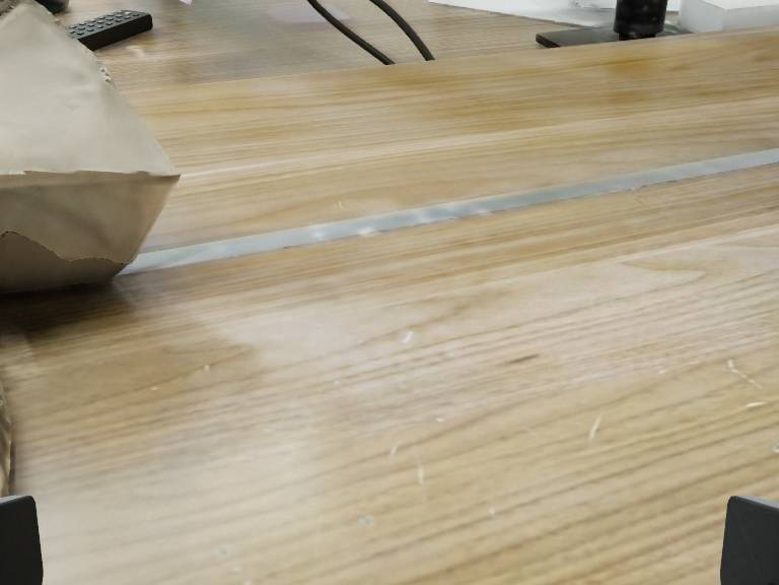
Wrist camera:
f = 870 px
The Euclidean distance from the gripper fingertips to point (139,381) is 9.2 inches.
In the pointing direction, the distance still to close between the jaws and point (48,78) is 9.1 inches.
For alignment with point (766,241), the direction of travel is right.
